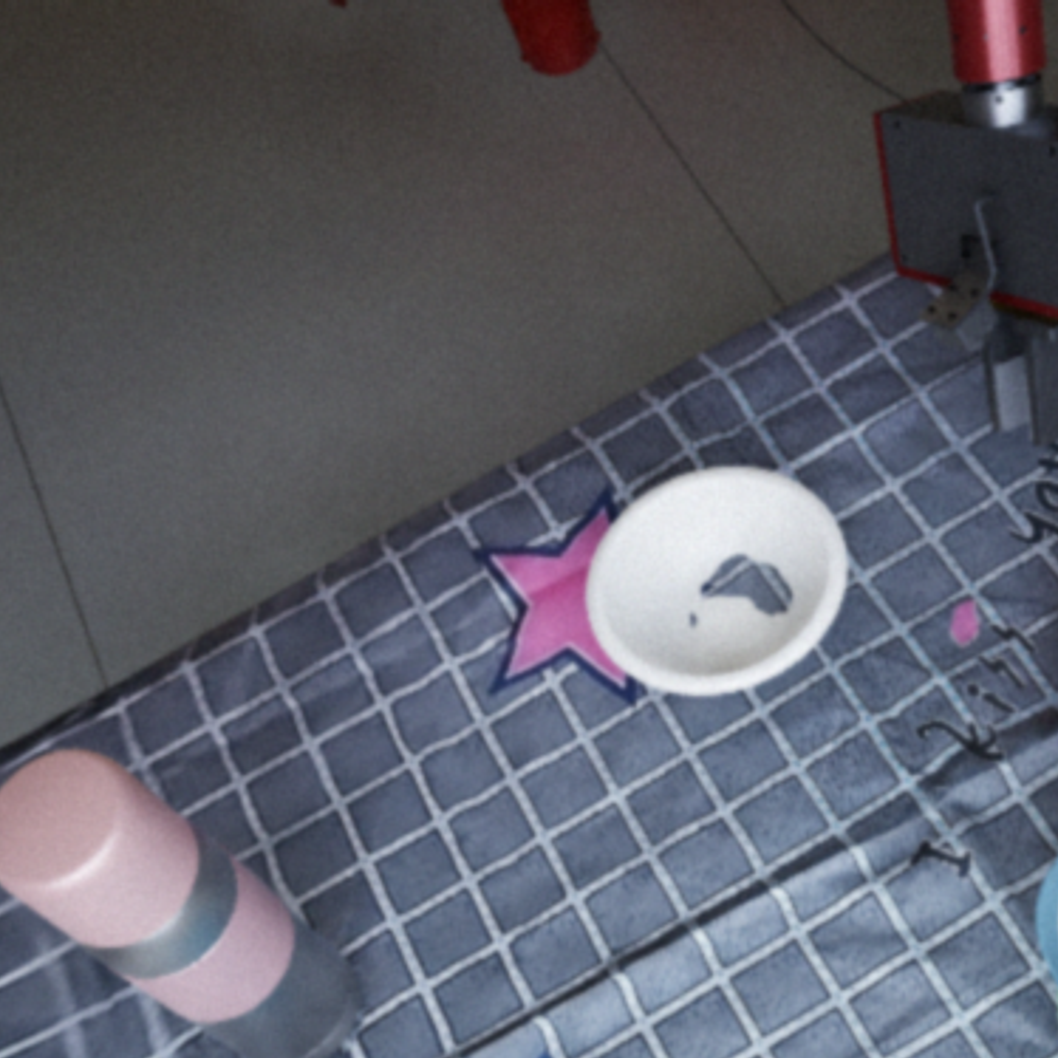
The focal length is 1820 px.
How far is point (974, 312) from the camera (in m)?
0.860
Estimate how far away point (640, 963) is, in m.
0.893
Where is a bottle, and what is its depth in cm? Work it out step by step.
Pixel: (295, 1014)
Edges: (186, 1018), (285, 903)
Apparent size = √((285 - 186)² + (1018 - 903)²) = 152 px
Real size ≈ 6.7 cm
Distance = focal length · real size / apparent size = 1820 · 6.7 / 152 = 80.2 cm
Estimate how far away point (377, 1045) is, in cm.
90.9
